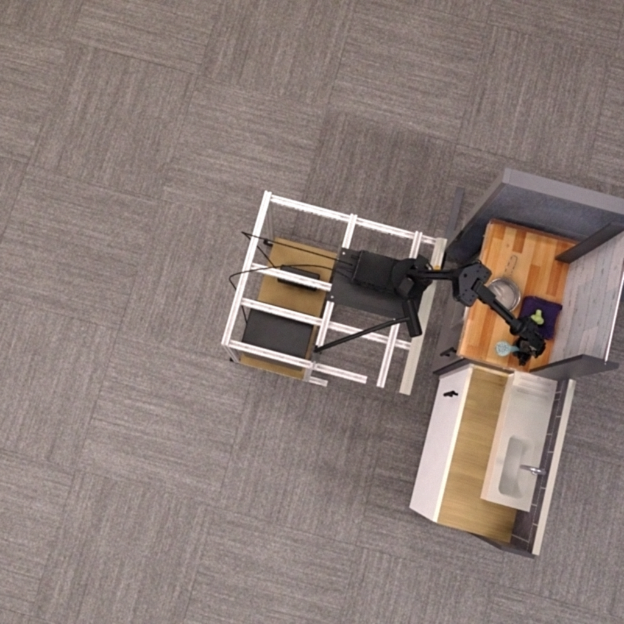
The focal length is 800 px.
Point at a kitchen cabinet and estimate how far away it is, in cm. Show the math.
Position in the image: (430, 459)
Edges: (422, 515), (456, 373)
Apparent span = sqrt((456 - 422)^2 + (515 - 373)^2) = 146 px
Real span: about 45.4 cm
Depth = focal length * real span / apparent span = 800 * 45.4 / 146 = 248.8 cm
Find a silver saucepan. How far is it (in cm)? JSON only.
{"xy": [501, 287], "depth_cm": 227.2}
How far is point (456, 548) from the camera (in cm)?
274.1
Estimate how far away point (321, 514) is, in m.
2.75
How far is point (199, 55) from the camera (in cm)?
299.6
